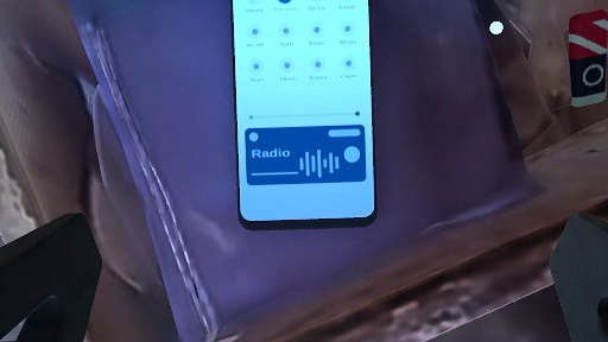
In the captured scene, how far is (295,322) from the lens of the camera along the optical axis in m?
0.19

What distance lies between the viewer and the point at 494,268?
0.563 feet

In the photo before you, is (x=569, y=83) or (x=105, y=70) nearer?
(x=105, y=70)

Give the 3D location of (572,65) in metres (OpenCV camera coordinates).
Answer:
(0.174, -0.068, 0.290)

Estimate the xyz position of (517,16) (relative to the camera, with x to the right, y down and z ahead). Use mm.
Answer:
(132, -96, 278)

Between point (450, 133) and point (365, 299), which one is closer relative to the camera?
point (365, 299)

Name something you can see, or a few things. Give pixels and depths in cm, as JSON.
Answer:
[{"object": "smartphone", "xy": [330, 130], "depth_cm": 22.8}]

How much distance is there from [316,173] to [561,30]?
19.1 cm

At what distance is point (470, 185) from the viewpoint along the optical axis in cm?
24.9

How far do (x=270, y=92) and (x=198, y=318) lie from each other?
120mm

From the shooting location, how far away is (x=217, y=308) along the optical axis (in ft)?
0.75

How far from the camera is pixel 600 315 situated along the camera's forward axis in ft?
0.25

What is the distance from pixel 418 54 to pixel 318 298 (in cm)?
13.7

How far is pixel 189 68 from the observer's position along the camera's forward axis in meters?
0.23

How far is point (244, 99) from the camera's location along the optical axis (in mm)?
227

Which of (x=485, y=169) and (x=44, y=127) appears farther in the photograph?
(x=485, y=169)

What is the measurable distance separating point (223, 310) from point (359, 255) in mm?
75

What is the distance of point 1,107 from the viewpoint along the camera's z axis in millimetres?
192
